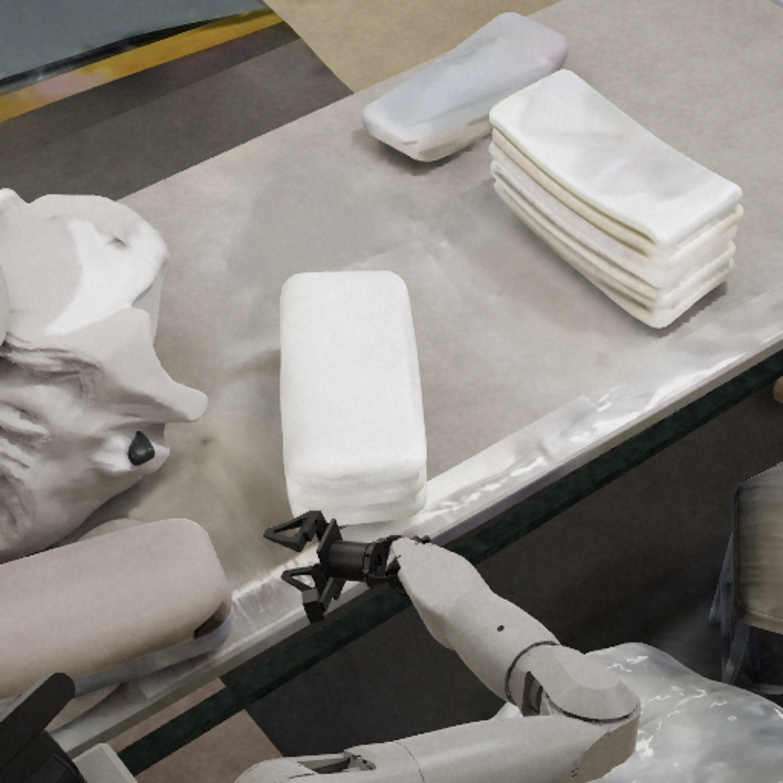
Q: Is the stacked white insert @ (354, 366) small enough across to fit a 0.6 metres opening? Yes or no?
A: Yes.
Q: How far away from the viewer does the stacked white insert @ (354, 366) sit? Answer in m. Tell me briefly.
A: Estimated at 2.68 metres.
